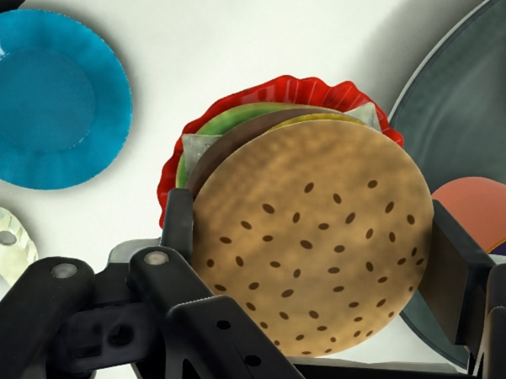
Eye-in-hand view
- fingertips → the blue plate at (x=29, y=102) (centimeters): 18.5
